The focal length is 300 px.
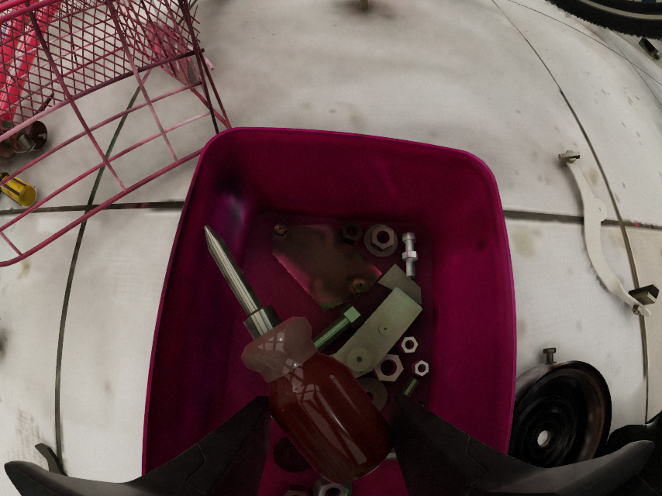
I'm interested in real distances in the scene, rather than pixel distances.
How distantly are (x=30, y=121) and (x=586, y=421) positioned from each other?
39.6 cm

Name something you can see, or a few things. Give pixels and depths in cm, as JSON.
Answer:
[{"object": "plate", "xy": [314, 262], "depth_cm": 17.7}, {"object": "pink wire basket", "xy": [174, 44], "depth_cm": 20.4}, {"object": "small red screwdriver", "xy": [306, 408], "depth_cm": 7.4}]

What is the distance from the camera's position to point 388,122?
225 mm

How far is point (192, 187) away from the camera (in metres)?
0.120

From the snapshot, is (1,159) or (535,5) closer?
(1,159)

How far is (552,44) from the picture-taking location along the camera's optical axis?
1.086 ft

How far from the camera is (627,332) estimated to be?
0.567ft

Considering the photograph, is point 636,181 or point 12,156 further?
point 636,181

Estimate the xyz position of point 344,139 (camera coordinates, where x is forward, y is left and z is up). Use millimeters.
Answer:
(136, -7, 51)

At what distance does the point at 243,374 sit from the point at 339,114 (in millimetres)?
198

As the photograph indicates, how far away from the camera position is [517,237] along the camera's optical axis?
196 millimetres

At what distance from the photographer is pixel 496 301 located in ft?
0.393

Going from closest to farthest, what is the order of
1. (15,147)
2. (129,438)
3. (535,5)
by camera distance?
(129,438), (15,147), (535,5)

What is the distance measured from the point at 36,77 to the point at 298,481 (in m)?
0.602

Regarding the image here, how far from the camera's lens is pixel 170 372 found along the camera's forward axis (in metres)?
0.104

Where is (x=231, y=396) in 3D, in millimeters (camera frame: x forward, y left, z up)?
(149, 54, -83)

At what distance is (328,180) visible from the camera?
161mm

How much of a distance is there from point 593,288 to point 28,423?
465mm
